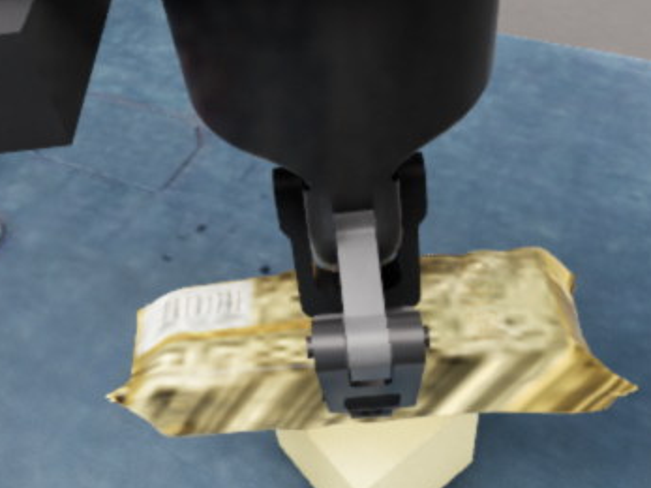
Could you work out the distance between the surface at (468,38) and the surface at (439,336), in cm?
12.7 cm

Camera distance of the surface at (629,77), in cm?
55.3 cm

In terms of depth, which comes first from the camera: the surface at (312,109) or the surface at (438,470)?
the surface at (312,109)

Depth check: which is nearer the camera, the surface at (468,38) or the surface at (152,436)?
the surface at (468,38)

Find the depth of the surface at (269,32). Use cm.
13.1 cm

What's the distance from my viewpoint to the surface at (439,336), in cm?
24.9 cm

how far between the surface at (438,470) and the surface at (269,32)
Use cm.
26.2 cm

